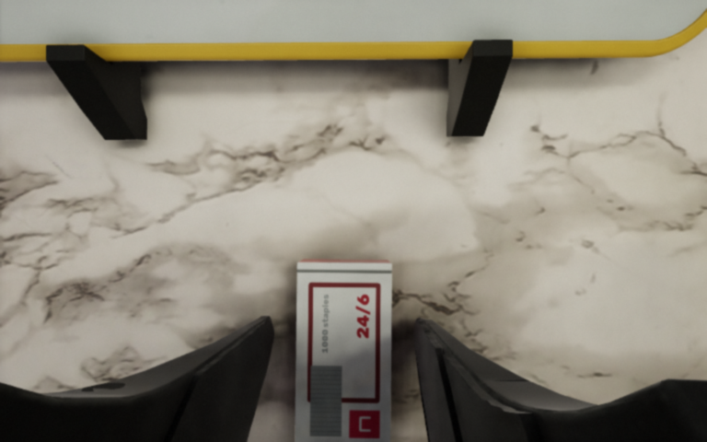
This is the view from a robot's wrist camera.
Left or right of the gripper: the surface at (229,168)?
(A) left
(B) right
A

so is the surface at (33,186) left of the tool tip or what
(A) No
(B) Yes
B

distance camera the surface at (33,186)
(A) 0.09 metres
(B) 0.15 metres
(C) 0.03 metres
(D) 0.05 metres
B

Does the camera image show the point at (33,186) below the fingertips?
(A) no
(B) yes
A

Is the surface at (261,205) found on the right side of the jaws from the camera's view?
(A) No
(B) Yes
A

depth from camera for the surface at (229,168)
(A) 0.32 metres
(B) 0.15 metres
B

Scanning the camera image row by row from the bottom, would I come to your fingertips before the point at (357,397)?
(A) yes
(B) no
B

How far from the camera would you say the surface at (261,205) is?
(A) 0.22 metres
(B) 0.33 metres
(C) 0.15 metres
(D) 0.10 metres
C

